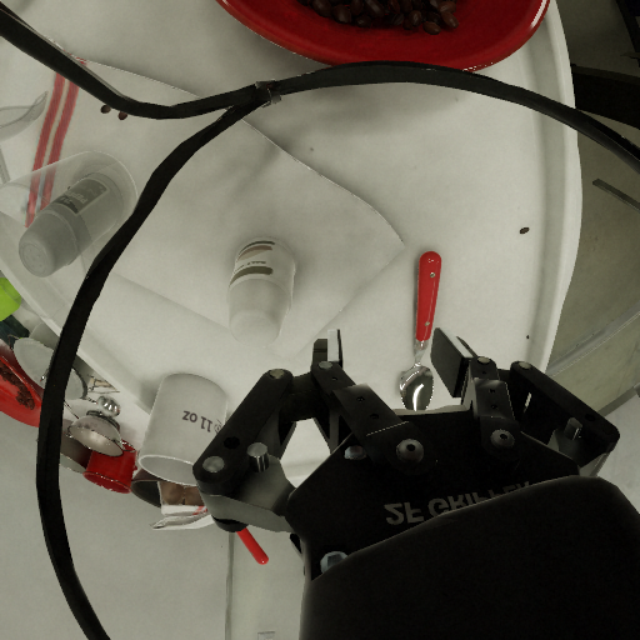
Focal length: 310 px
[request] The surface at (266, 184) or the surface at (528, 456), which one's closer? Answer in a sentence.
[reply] The surface at (528, 456) is closer to the camera.
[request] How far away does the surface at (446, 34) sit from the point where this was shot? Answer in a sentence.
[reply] The camera is 0.096 meters from the surface at (446, 34).
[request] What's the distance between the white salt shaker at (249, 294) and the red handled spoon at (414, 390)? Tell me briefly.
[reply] ~0.230 meters
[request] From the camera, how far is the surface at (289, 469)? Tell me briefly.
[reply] Roughly 0.455 meters.
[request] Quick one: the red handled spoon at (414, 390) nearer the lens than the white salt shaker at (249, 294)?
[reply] No.
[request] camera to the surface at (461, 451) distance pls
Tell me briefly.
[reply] About 0.075 meters from the camera.
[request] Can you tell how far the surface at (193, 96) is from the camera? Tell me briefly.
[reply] About 0.132 meters.
